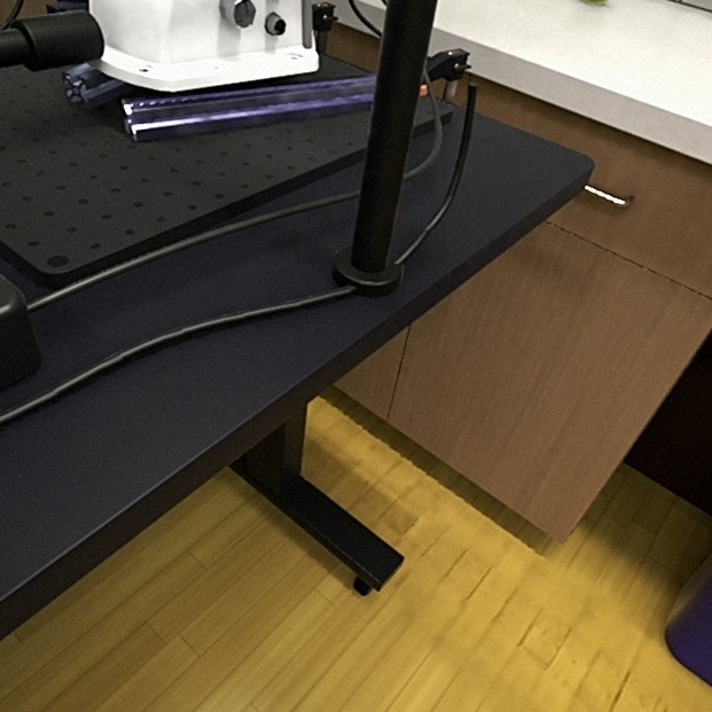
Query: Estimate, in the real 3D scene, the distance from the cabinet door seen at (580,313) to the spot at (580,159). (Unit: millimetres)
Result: 348
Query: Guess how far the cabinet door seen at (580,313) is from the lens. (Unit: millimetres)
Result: 913
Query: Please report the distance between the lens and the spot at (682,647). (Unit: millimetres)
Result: 1083
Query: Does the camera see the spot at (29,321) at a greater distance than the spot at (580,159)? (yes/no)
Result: No.
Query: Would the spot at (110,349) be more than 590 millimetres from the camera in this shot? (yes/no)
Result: No.
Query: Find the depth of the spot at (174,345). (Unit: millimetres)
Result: 343
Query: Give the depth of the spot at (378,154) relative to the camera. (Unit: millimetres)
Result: 345
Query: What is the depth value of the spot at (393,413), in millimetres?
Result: 1312
